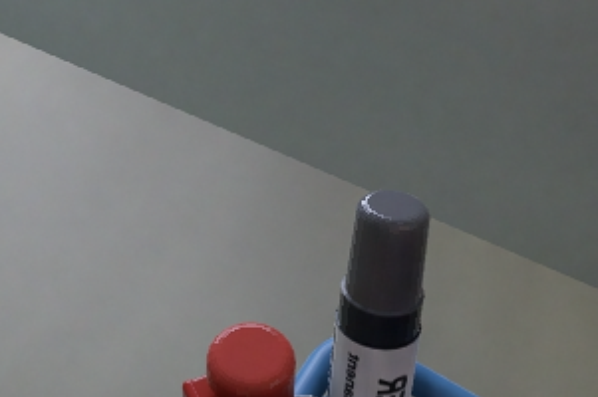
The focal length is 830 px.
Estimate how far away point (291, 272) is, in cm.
31.5
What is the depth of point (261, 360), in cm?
9.1
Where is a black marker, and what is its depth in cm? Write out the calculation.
Pixel: (368, 360)
Edges: (331, 345), (416, 357)
Span in the image = sqrt((416 - 331)^2 + (357 - 345)^2) = 86 px
Physical span ≈ 1.6 cm
Depth = focal length * physical span / span in the image = 830 * 1.6 / 86 = 15.4 cm
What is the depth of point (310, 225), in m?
0.34
